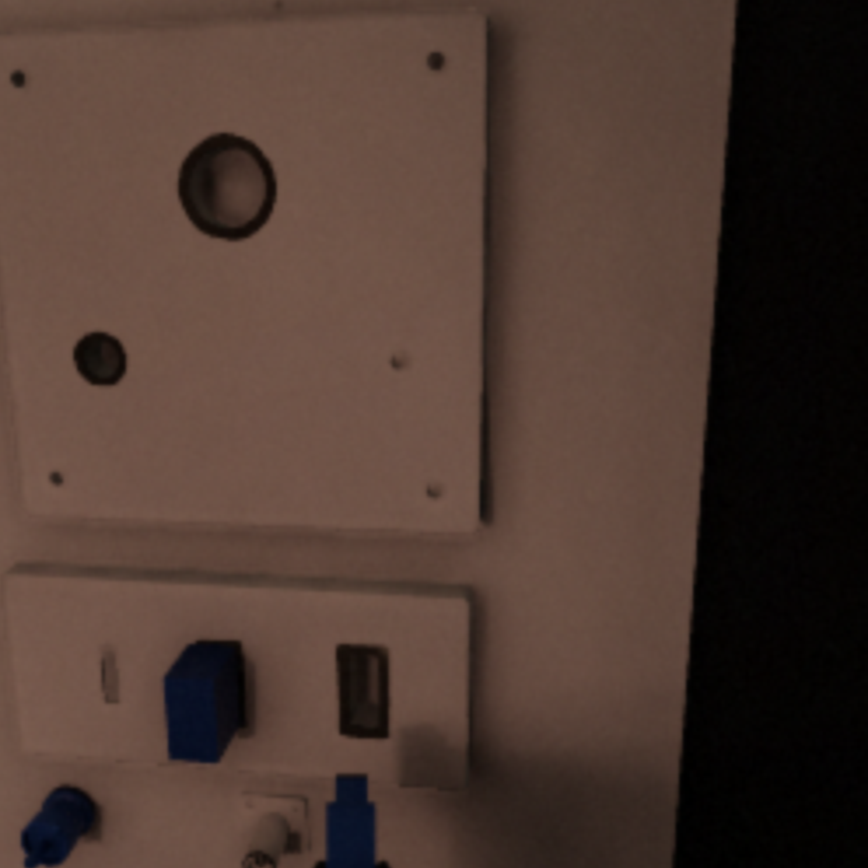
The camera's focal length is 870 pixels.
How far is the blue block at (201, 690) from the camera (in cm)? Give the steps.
True span ~ 2.6 cm
Endpoints: (201, 644), (201, 763)
Span in pixels = 763 - 644 = 119 px
Depth = focal length * true span / span in pixels = 870 * 2.6 / 119 = 19.0 cm
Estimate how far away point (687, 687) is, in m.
0.211
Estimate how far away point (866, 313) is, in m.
0.186
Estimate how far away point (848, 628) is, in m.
0.202
